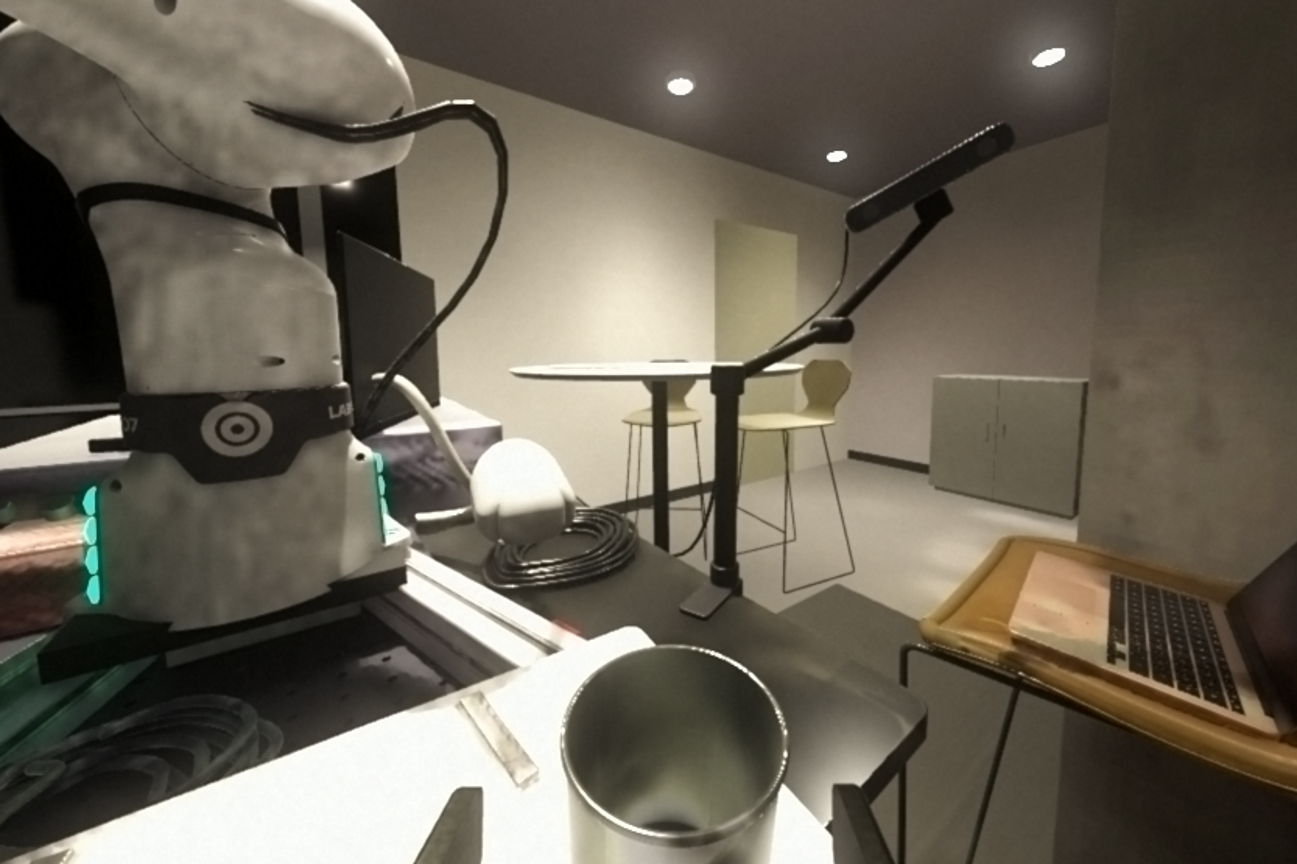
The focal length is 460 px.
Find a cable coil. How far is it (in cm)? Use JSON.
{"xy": [203, 743], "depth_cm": 23.7}
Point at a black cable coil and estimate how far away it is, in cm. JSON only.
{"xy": [527, 579], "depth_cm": 43.3}
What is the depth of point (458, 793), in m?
0.106
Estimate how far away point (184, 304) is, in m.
0.272
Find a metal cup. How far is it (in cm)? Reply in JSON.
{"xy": [639, 832], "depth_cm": 10.0}
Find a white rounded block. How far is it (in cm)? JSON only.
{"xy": [514, 508], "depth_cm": 47.4}
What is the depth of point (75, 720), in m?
0.264
